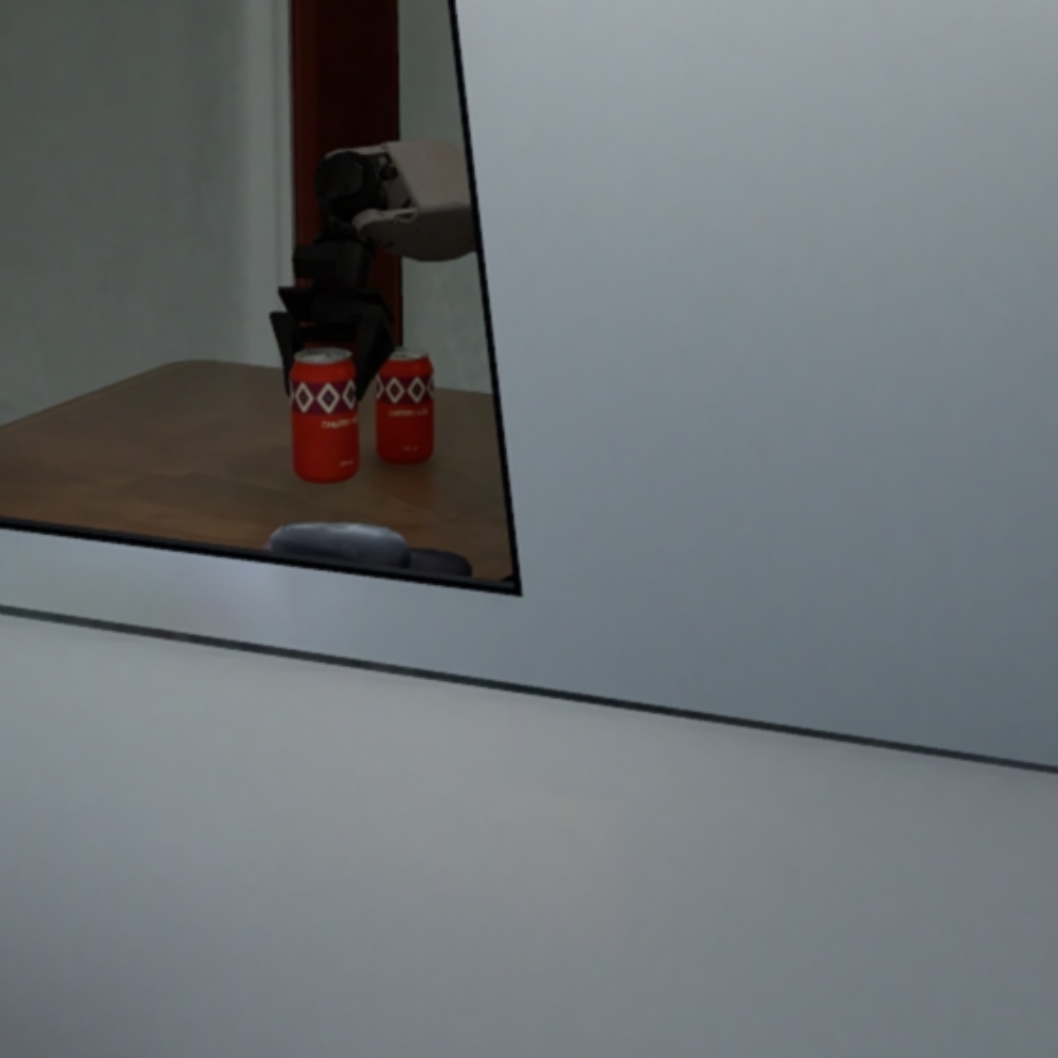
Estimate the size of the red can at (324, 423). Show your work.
Actual size ≈ 13.2 cm
Edges: (324, 348), (324, 483)
Apparent size = 483 − 348 = 135 px
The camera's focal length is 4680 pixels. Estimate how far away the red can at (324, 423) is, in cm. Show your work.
Distance = focal length × actual size / apparent size = 4680 × 13.2 / 135 = 457.6 cm
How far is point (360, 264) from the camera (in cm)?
452.2
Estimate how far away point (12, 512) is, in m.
4.984
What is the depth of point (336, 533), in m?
4.023
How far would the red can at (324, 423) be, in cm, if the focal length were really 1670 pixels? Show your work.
Distance = focal length × actual size / apparent size = 1670 × 13.2 / 135 = 163.3 cm
